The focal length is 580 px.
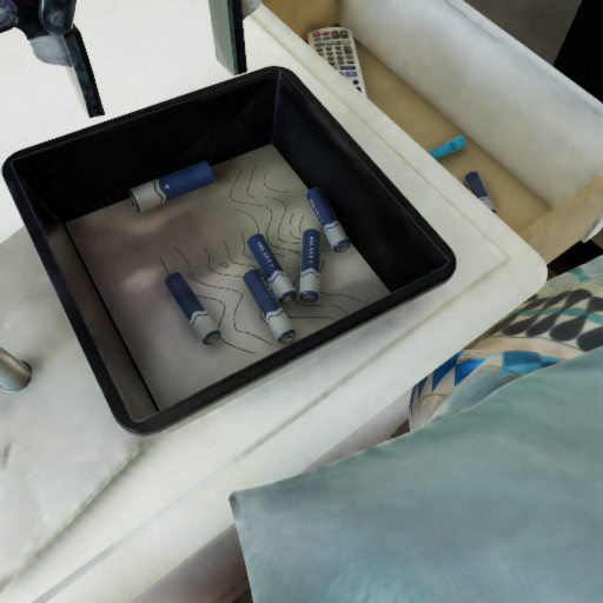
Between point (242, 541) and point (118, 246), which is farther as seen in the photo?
point (118, 246)

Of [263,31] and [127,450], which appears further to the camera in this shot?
[263,31]

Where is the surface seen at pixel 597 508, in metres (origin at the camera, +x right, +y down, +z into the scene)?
(0.108, 0.075, 0.211)

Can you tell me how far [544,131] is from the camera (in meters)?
0.513

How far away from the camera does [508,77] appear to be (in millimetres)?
514

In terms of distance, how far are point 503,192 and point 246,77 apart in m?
0.329

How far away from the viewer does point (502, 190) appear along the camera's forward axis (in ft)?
1.869

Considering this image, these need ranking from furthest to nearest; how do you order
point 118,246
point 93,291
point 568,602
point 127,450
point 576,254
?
point 576,254, point 118,246, point 93,291, point 127,450, point 568,602

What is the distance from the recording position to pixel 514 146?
21.89 inches

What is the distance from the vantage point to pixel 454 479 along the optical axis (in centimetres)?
21.6

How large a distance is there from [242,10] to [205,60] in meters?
0.174

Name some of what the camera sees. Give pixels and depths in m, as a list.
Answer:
- large battery [167,186]: 0.330 m
- small battery [264,258]: 0.310 m

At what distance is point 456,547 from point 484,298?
16.3 cm

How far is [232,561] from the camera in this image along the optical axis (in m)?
0.538

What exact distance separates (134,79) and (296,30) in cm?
30.8

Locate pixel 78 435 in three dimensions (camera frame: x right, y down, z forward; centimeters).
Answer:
(-10.8, 6.5, 28.0)

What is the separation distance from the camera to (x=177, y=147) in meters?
0.338

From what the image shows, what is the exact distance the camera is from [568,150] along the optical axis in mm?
503
